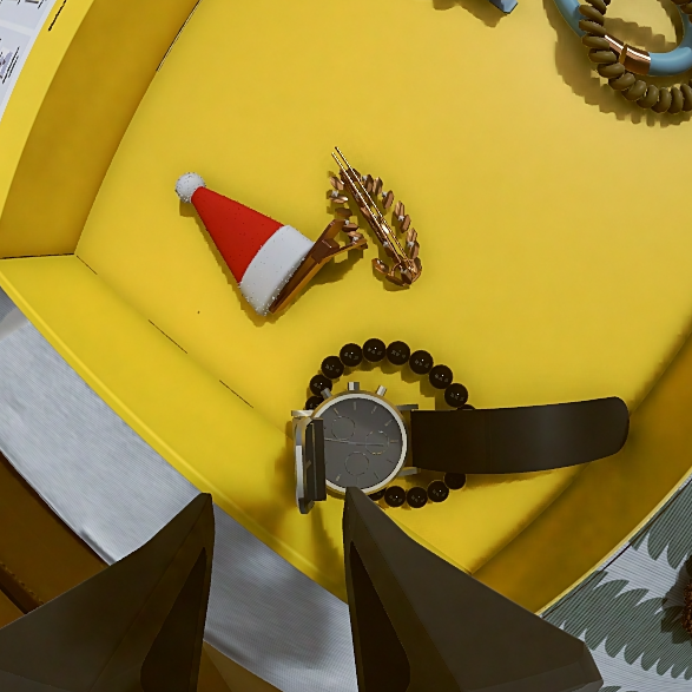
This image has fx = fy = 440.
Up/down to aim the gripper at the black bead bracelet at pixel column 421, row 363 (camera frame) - up
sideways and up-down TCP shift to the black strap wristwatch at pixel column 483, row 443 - right: 6.4 centimeters, up: 0.6 centimeters
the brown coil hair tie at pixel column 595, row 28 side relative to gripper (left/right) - right
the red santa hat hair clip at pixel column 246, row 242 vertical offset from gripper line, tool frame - up: 5.8 centimeters
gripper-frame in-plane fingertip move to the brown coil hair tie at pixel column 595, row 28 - right: 10.7 centimeters, up: 14.5 centimeters
